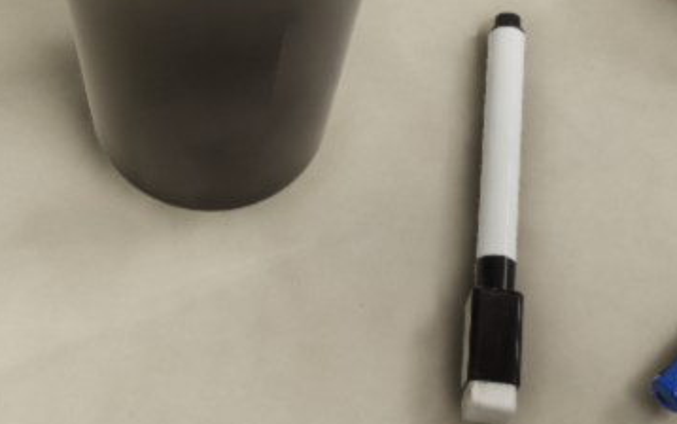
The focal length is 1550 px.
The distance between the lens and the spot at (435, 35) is 41.6cm.
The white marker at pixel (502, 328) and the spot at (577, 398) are 2.6cm apart.
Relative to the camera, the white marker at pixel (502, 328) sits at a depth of 36.6cm.
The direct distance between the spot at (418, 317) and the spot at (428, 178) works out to 3.8cm.
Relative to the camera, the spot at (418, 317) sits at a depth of 37.9cm.
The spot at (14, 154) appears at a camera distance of 38.8cm.
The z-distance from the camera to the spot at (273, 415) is 36.5cm.
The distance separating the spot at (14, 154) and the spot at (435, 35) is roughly 11.7cm.
